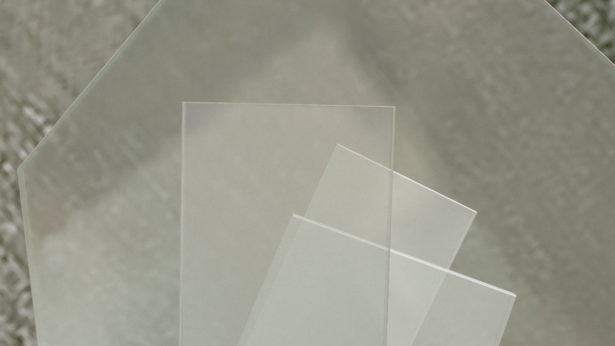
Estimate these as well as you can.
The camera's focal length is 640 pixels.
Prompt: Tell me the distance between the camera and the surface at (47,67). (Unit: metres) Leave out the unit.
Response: 0.139

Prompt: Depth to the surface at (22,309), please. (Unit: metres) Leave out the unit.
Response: 0.144

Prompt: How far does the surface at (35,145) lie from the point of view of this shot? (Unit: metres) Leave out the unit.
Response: 0.141

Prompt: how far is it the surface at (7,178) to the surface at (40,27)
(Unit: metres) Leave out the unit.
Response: 0.034

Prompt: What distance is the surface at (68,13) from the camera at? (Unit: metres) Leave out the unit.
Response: 0.139

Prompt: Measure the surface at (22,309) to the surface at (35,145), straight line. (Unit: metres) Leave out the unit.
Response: 0.037

